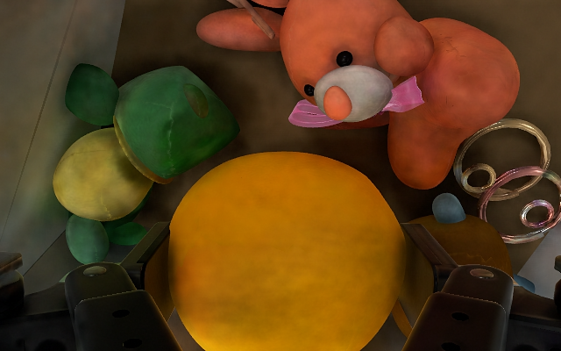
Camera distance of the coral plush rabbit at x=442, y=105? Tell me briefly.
The camera is 4.5 inches from the coral plush rabbit at x=442, y=105.

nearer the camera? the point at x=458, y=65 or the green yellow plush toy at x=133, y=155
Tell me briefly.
Going with the point at x=458, y=65.

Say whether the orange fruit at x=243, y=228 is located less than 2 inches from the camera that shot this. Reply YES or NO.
NO

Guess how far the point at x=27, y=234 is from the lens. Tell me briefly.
Estimated at 5.4 inches.

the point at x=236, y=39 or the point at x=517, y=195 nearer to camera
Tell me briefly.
The point at x=236, y=39.

